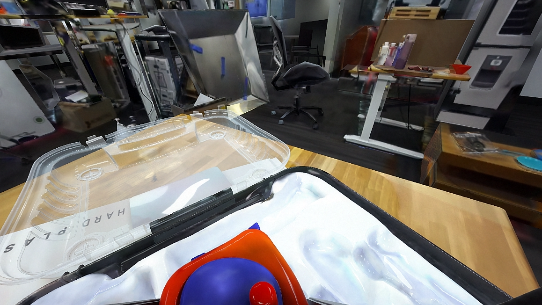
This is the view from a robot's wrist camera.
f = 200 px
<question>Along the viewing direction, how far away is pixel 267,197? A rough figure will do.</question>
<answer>9 in</answer>
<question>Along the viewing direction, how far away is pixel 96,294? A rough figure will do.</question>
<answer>5 in</answer>
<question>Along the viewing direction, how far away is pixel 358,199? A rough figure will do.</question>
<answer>8 in</answer>
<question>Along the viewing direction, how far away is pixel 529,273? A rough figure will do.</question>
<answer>11 in</answer>
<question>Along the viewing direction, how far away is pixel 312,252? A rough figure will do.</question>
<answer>6 in</answer>
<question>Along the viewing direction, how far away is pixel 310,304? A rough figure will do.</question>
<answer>3 in</answer>
